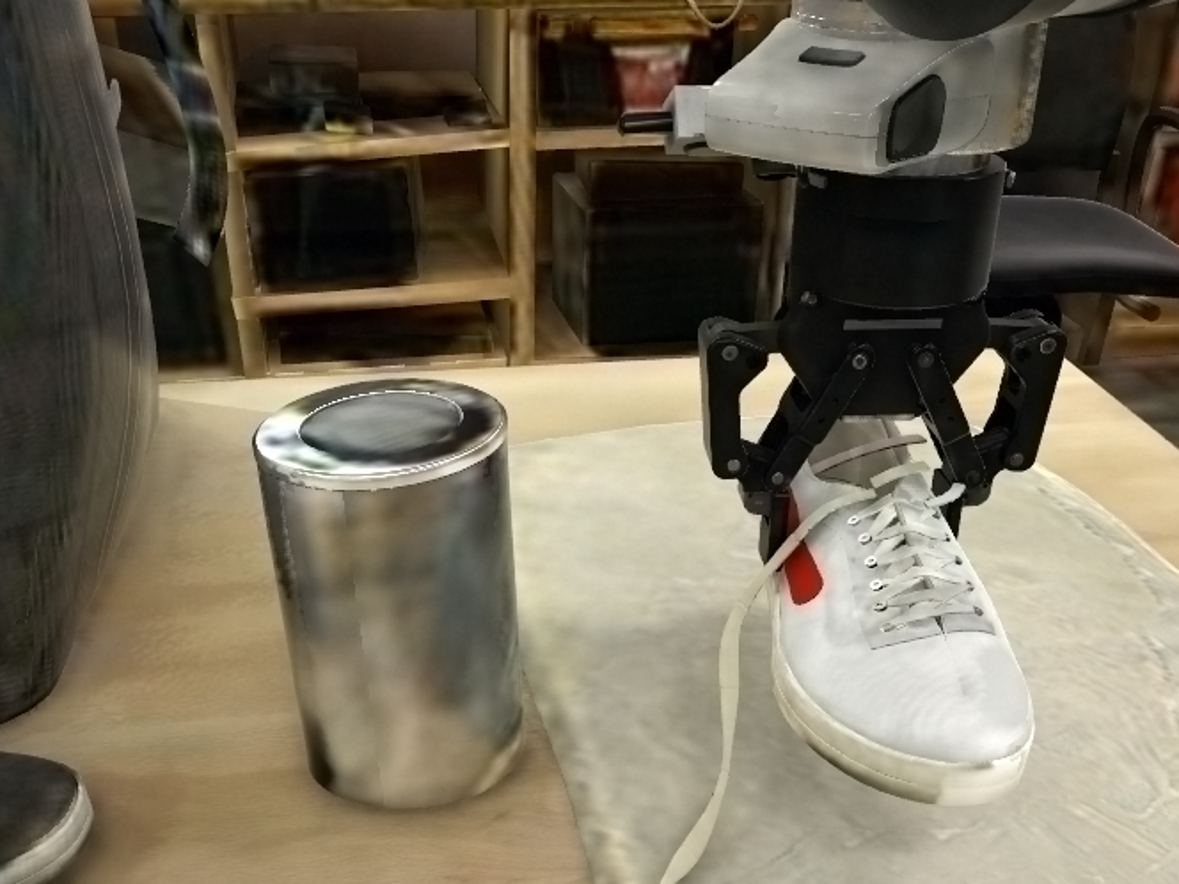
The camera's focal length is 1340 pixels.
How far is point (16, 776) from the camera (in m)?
0.512
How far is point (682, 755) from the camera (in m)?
0.589
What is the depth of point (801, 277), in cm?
50.1
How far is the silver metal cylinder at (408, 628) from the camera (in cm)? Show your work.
True span ~ 9.3 cm
Endpoints: (286, 644), (518, 614)
Span in the image = sqrt((518 - 286)**2 + (644 - 614)**2) = 234 px
Depth = focal length * true span / span in the image = 1340 * 9.3 / 234 = 53.3 cm
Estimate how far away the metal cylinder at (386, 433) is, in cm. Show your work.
True span ~ 9.5 cm
Endpoints: (252, 448), (507, 420)
Span in the image = sqrt((507 - 252)**2 + (448 - 420)**2) = 257 px
Depth = focal length * true span / span in the image = 1340 * 9.5 / 257 = 49.5 cm
